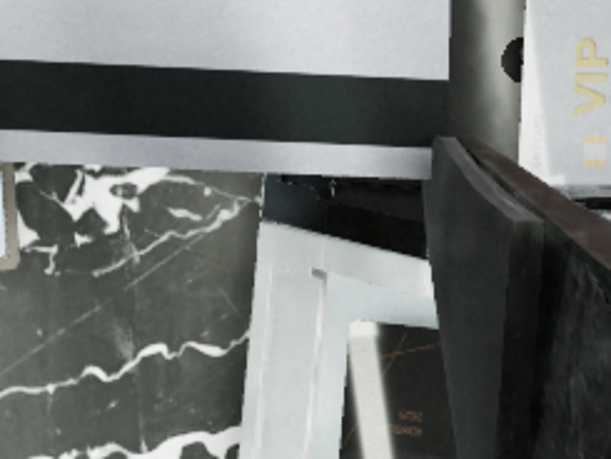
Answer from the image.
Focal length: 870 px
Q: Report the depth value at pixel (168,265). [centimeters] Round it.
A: 31 centimeters
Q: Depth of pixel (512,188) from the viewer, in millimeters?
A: 122 millimeters
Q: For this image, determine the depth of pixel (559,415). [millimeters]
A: 108 millimeters
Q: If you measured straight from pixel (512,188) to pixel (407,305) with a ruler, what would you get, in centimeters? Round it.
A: 20 centimeters
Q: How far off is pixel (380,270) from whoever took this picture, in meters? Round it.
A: 0.25 meters
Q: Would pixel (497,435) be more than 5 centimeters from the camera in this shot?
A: Yes
